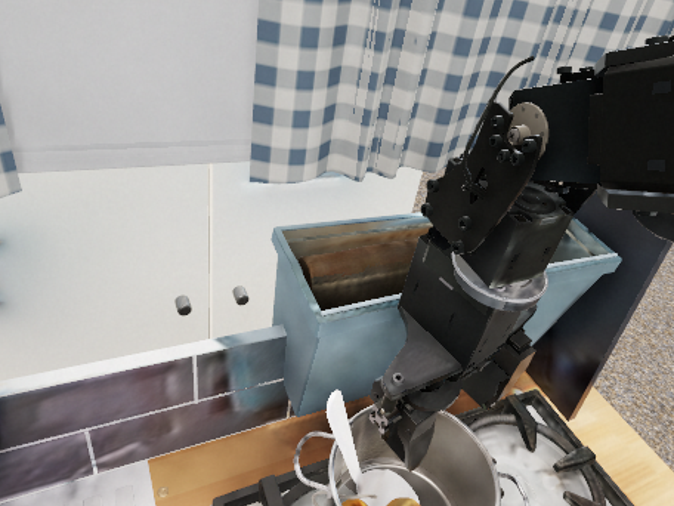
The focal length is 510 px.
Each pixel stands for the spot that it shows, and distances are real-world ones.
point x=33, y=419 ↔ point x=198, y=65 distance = 219 mm.
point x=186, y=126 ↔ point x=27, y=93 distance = 58 mm.
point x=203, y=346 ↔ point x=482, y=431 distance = 231 mm.
